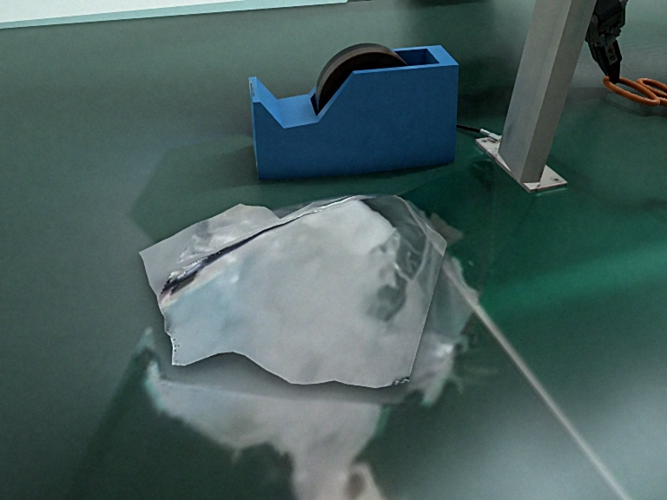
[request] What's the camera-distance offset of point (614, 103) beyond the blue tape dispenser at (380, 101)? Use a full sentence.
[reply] Along the optical axis, point (614, 103) is offset behind the blue tape dispenser at (380, 101) by 6.9in.
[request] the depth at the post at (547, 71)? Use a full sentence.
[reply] Along the camera's viewing axis, the post at (547, 71) is 17.4in out.
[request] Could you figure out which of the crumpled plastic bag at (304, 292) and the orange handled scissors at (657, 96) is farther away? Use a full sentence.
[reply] Between the orange handled scissors at (657, 96) and the crumpled plastic bag at (304, 292), the one that lies farther from the camera is the orange handled scissors.
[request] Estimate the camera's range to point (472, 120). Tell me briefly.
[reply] Point (472, 120) is at a depth of 23.7in.
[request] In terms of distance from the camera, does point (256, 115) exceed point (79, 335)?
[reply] yes
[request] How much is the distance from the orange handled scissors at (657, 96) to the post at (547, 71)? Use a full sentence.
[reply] The distance separating the orange handled scissors at (657, 96) and the post at (547, 71) is roughly 10.7in.
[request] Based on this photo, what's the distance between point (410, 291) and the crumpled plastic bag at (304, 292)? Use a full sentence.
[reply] The actual distance between point (410, 291) and the crumpled plastic bag at (304, 292) is close to 2.9in.
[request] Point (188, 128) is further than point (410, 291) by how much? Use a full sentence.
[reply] From the camera, point (188, 128) is more distant than point (410, 291) by 7.5in.
